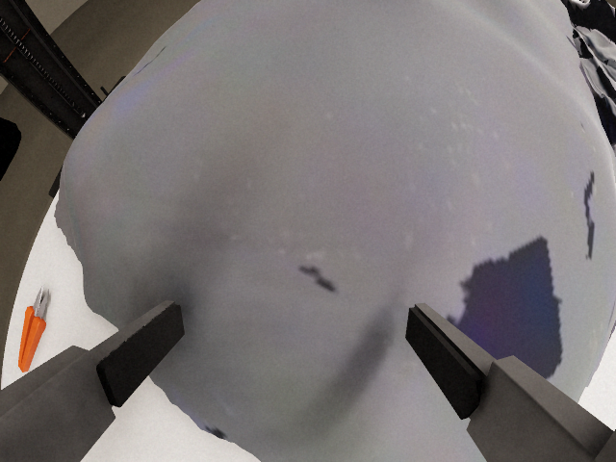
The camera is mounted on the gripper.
The depth of the orange handled thread snips located at [27, 343] exceeds that of point [603, 198] by 0.026m.
The z-distance from the camera to point [411, 188] is 0.109m.
The scene depth at point [454, 427] is 0.094m.
The distance from the camera to point [543, 250] is 0.105m.
The distance between the lens and point [351, 447] is 0.089m.
The distance from the camera to point [588, 253] is 0.102m.
